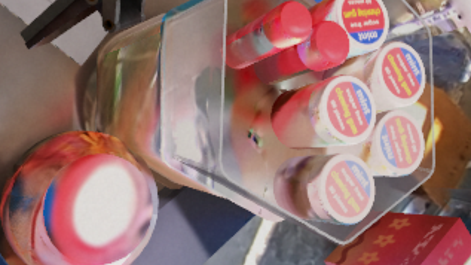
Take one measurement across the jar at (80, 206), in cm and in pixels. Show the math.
Actual size ≈ 14.4 cm
Opposite edges: (1, 198), (157, 214)
Apparent size = √((157 - 1)² + (214 - 198)²) = 157 px
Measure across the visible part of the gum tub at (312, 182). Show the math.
Actual size ≈ 7.6 cm
Opposite edges: (273, 189), (374, 189)
Apparent size = 374 - 273 = 101 px
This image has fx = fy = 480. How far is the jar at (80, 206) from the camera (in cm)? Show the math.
Distance = focal length · actual size / apparent size = 480 · 14.4 / 157 = 44.0 cm
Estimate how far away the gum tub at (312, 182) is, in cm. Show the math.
Distance = focal length · actual size / apparent size = 480 · 7.6 / 101 = 36.1 cm
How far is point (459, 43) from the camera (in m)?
1.511
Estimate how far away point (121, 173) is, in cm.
41.1
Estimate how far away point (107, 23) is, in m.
0.272
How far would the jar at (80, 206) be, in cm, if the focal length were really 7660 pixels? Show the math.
Distance = focal length · actual size / apparent size = 7660 · 14.4 / 157 = 702.6 cm
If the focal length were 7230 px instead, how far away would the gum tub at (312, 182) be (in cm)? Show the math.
Distance = focal length · actual size / apparent size = 7230 · 7.6 / 101 = 544.0 cm
